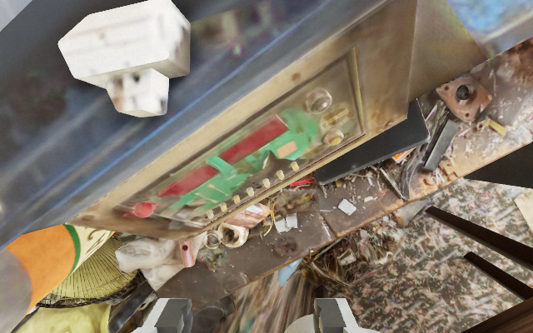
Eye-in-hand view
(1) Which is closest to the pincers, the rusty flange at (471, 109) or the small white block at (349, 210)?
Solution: the small white block
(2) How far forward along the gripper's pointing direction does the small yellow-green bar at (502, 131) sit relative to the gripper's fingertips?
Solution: approximately 21.3 centimeters
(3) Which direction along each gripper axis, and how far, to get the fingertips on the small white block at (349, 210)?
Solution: right 13.4 centimeters; down 4.8 centimeters; forward 22.9 centimeters
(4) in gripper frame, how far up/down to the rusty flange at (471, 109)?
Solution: up 10.2 centimeters
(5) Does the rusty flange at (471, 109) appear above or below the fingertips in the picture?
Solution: above
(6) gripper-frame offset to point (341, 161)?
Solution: right 11.7 centimeters; up 2.9 centimeters; forward 22.9 centimeters
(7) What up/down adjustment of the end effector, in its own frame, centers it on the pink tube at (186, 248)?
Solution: down 11.0 centimeters
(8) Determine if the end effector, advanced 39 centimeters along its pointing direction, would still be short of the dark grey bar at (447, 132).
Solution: no
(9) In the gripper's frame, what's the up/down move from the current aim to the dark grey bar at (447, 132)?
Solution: up 7.1 centimeters
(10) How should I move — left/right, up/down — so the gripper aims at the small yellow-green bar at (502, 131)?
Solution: right 32.7 centimeters; up 7.3 centimeters
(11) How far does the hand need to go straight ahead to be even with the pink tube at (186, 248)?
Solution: approximately 22.2 centimeters
